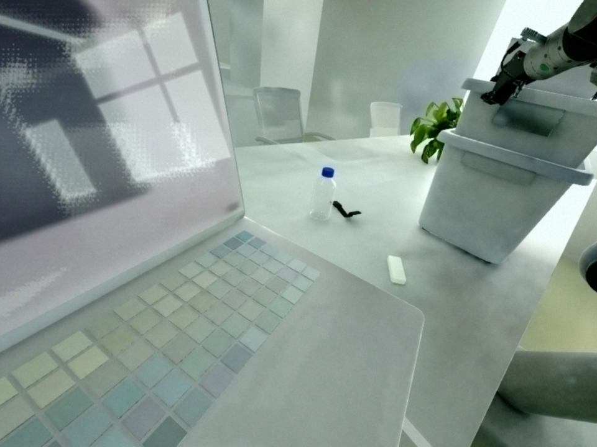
What's the 3D distance the storage bin located at column 489, row 208 to the clear bottle located at column 325, row 185?
a: 172 millimeters
b: 260 millimeters
c: 394 millimeters
c
What's the 3D distance the green potted plant located at column 449, row 117 to the white eraser located at column 400, row 275?
a: 1697 millimeters
b: 1095 millimeters
b
What's the 3D distance point column 84, row 171 to point column 350, row 288?
a: 25 millimeters
b: 112 millimeters
c: 53 millimeters
d: 235 millimeters
d
What's the 3D distance point column 232, row 246 to point column 327, row 349?
a: 302 millimeters
b: 144 millimeters
b
What's the 3D distance point column 41, row 19 to point column 206, row 102?
a: 54 millimeters
b: 466 millimeters
c: 111 millimeters
d: 227 millimeters
c
Checking: how far is the storage bin located at column 489, row 208 from my camera right now?
a: 566 millimeters
b: 1179 millimeters
a
Does the white eraser located at column 400, row 275 lie beyond 1200 millimeters of the camera?
a: No
b: Yes
a
I want to know how far the clear bottle located at column 325, row 185 is from the camera.
a: 642 millimeters
b: 435 millimeters
a
